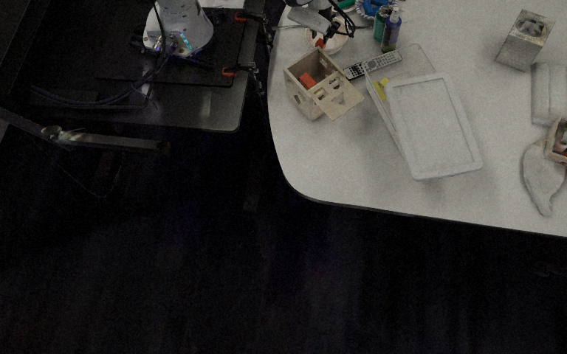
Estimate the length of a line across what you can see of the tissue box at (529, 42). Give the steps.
Real size ≈ 10.6 cm
Opposite edges: (509, 32), (541, 49)
Size in pixels = √((541 − 509)² + (49 − 32)²) = 36 px
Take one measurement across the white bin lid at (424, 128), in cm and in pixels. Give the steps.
Real size ≈ 20.7 cm
Opposite edges: (398, 137), (465, 115)
Size in pixels = √((465 − 398)² + (137 − 115)²) = 71 px
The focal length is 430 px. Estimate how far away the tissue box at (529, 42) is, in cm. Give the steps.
Depth = focal length × real size ÷ size in pixels = 430 × 10.6 ÷ 36 = 126.6 cm
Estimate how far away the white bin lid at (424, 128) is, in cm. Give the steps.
Depth = focal length × real size ÷ size in pixels = 430 × 20.7 ÷ 71 = 125.4 cm
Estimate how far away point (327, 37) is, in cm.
144.0
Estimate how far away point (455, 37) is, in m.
1.51
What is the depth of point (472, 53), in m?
1.48
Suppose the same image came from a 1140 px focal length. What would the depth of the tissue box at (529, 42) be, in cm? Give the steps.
Depth = focal length × real size ÷ size in pixels = 1140 × 10.6 ÷ 36 = 335.7 cm
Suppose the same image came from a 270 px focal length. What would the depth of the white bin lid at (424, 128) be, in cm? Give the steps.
Depth = focal length × real size ÷ size in pixels = 270 × 20.7 ÷ 71 = 78.7 cm
